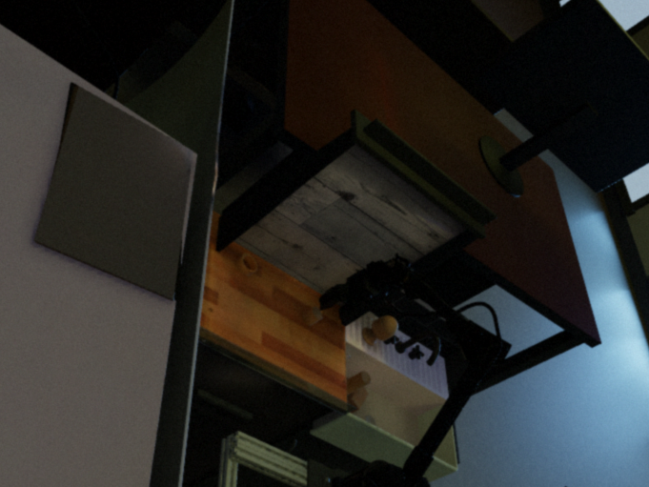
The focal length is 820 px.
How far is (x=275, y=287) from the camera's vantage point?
160.8 cm

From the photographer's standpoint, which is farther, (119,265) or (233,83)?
(233,83)

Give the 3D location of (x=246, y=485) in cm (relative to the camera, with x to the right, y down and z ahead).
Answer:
(-17.5, 54.3, 185.2)

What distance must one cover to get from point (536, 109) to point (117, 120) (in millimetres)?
1319

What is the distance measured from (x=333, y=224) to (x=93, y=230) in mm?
566

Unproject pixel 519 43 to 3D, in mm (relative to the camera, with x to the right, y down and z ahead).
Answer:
(487, -499, 2047)

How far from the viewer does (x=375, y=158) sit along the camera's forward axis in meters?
1.424

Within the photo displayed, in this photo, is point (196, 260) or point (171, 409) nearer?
point (171, 409)

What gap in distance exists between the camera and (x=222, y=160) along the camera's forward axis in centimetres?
176.7

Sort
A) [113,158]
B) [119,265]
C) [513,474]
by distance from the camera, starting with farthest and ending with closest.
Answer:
[513,474]
[113,158]
[119,265]

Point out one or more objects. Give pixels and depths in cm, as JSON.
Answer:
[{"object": "wooden cup", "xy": [375, 325], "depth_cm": 172.2}, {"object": "grey rectangular slab", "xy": [121, 208], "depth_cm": 114.1}]

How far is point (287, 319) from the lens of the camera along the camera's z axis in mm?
1585

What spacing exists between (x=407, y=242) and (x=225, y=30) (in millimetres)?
555

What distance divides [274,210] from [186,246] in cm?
25.1

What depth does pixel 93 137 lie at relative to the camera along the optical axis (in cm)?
117.0

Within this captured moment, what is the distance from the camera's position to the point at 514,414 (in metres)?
3.225

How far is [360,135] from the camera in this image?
1361 millimetres

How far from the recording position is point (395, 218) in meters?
1.539
